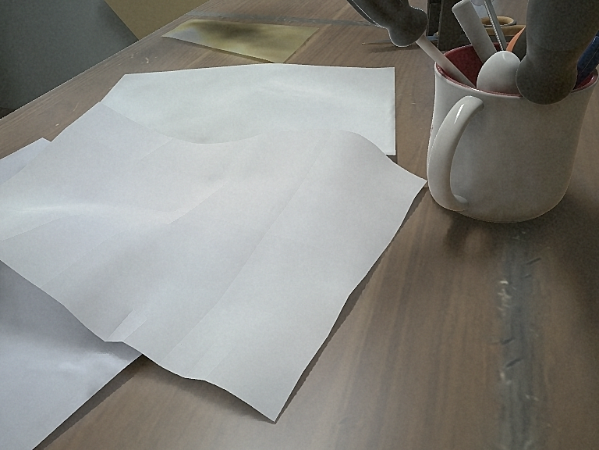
Query: How far apart, point to point, are the grey marker at 483,50 and the white paper at 238,270 in mm? Answer in a sentence.
Result: The distance from the grey marker at 483,50 to the white paper at 238,270 is 214 millimeters.
Query: distance camera the grey marker at 483,50
Measure in mm. Answer in a sentence.
Result: The grey marker at 483,50 has a depth from the camera of 375 millimeters.
Query: Does the camera see the black screwdriver at 414,25 at a greater distance than the spot at pixel 235,41? True or false?
Result: False.
